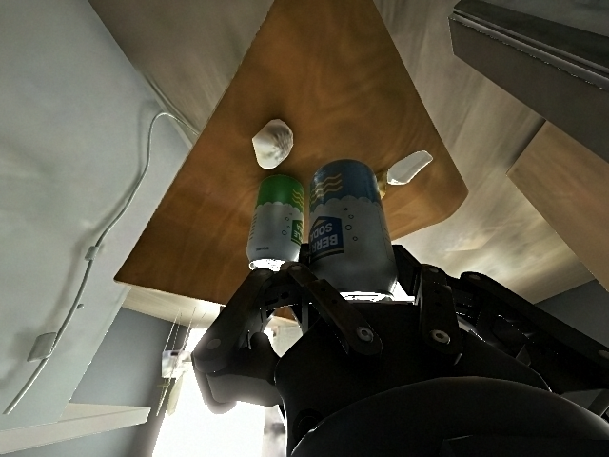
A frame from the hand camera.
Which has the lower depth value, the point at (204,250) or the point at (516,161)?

The point at (204,250).

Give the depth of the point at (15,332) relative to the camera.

37.9 centimeters.

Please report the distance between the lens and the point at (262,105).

19.7 centimeters.

